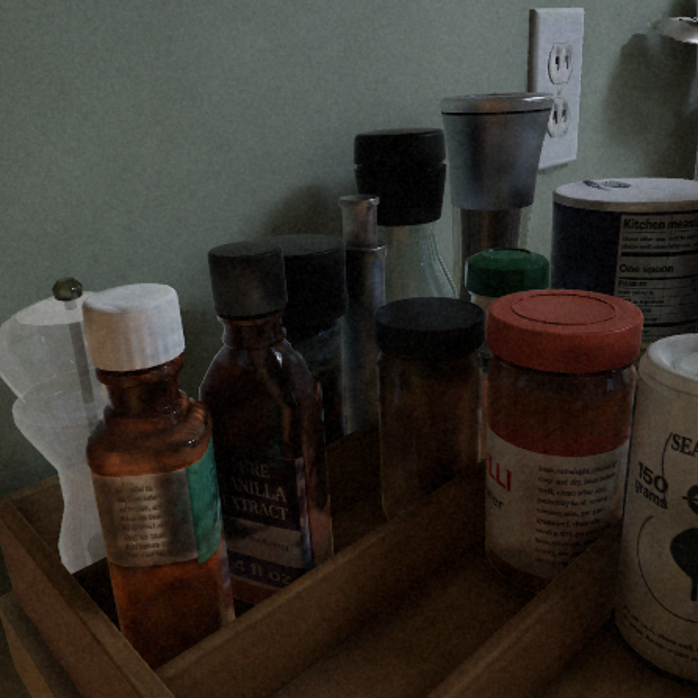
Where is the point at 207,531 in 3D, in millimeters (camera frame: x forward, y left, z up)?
(216, 46, -59)

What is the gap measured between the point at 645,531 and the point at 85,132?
0.891ft

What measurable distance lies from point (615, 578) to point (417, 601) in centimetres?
7.7

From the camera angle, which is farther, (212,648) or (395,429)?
(395,429)

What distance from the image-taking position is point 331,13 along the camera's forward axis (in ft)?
1.183

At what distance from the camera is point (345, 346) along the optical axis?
1.139 feet

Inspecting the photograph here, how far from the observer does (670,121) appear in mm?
672

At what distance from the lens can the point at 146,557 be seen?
8.33 inches

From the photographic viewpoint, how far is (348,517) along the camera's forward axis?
12.99 inches

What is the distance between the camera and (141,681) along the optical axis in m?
0.192

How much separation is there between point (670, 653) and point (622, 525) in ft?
0.146

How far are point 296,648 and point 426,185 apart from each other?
224 mm

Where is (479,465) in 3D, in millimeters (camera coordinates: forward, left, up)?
(301, -58, -52)

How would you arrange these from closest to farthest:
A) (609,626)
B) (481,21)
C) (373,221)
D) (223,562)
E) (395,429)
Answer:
(223,562)
(609,626)
(395,429)
(373,221)
(481,21)

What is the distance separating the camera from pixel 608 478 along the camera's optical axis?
25.4 cm

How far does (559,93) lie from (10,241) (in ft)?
1.374

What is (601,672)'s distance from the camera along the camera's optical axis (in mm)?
240

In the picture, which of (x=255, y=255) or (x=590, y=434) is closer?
(x=255, y=255)

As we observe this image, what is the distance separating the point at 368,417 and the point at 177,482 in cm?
16.3

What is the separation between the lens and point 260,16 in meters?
0.331

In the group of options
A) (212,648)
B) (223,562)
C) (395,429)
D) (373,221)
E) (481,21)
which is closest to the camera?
(212,648)

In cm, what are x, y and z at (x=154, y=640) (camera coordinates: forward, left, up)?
(22.3, 6.5, -9.7)
